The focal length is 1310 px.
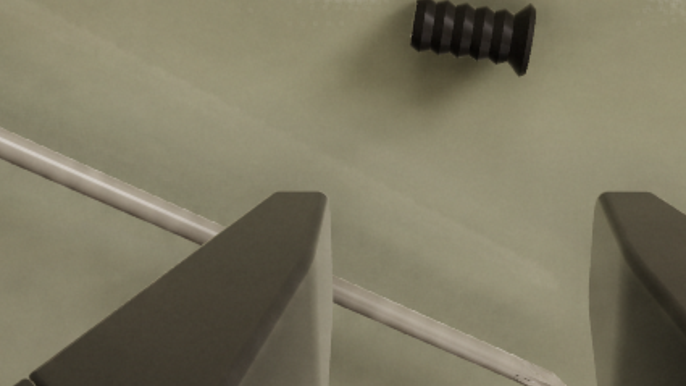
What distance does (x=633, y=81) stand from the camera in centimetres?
11.8

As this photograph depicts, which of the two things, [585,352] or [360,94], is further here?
[585,352]

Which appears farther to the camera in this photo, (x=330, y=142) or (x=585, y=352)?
(x=585, y=352)

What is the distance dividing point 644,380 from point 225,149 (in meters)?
0.057

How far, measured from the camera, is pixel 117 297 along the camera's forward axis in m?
0.144

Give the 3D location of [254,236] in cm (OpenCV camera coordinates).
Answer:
(-0.6, 0.3, 8.7)

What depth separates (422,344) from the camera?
14.8 centimetres

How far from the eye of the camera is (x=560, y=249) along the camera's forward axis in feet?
0.444

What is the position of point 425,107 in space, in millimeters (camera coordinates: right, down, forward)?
(8, -8, 121)

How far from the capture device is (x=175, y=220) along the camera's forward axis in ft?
0.396

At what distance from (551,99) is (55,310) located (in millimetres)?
61

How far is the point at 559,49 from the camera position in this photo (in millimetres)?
115

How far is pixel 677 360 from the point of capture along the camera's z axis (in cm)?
7.3

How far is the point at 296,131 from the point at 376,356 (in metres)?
0.037

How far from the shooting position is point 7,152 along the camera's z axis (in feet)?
0.376

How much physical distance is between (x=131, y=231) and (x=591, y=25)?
0.172ft

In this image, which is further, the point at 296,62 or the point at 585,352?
the point at 585,352
